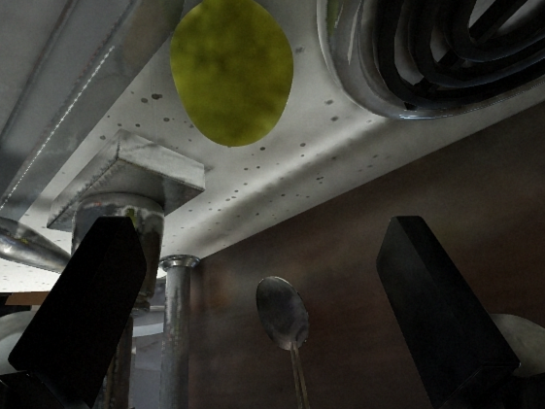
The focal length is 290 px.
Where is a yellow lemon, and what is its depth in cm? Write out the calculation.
Pixel: (211, 61)
Opposite edges: (183, 18), (279, 119)
Size in the image = sqrt((279 - 183)^2 + (119 - 18)^2) = 139 px
Physical size: about 4.0 cm
Distance from the camera = focal length * physical size / size in the image = 290 * 4.0 / 139 = 8.3 cm
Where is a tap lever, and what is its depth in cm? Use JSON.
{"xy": [21, 251], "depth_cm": 16.0}
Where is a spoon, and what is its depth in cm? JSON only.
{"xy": [279, 319], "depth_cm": 17.3}
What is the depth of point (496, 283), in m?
0.15
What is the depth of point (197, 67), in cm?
7.8
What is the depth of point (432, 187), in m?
0.19
